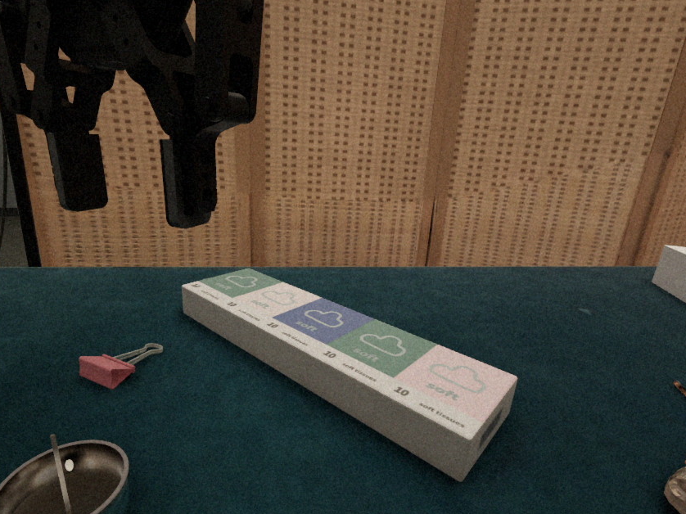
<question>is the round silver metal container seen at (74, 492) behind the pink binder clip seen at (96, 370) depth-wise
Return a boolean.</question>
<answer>false</answer>
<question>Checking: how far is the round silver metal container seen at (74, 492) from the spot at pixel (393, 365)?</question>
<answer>I'd say 18.1 centimetres.</answer>
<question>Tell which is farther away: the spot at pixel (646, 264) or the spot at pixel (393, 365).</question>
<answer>The spot at pixel (646, 264) sits farther back.</answer>
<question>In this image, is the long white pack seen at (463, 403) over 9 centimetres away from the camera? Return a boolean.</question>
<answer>true</answer>
